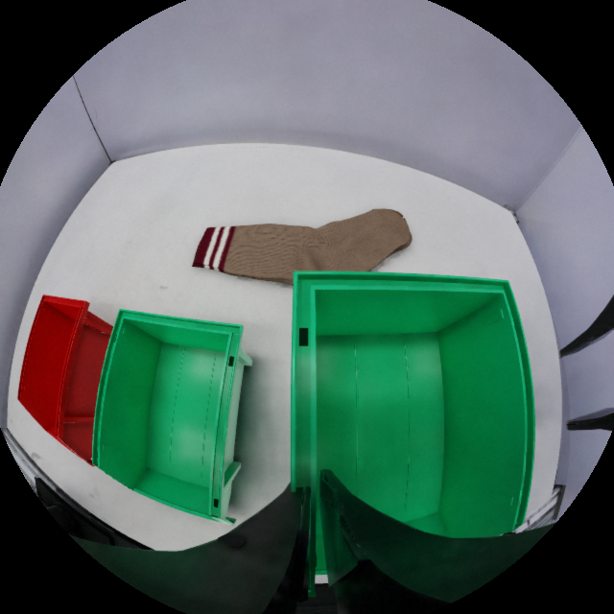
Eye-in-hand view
Question: The brown socks at pixel <278, 260> and pixel <115, 150>: how much farther off is the second one in mm? Just the number.
Answer: 104

Question: How far does pixel <462, 316> lie from the point of view of this shot in mm? Just the number.
Answer: 124

Question: Give the 3D distance separating the brown socks at pixel <278, 260> and pixel <413, 176>. Give it in mm. Just the number.
Answer: 358

Question: Compute the depth of pixel <413, 176> in camera coordinates. Give it in mm. Just the number.
Answer: 382

Question: Tell me how far into the scene pixel <379, 239> sits, measured from the camera. Give it in mm. Just the number.
Answer: 283

Question: Of the two, pixel <552, 235> and pixel <150, 491>, which is closest to the camera?
Answer: pixel <150, 491>

Question: Kindly provide the distance between pixel <150, 491> and pixel <552, 235>. Give it in mm. Just the number.
Answer: 877

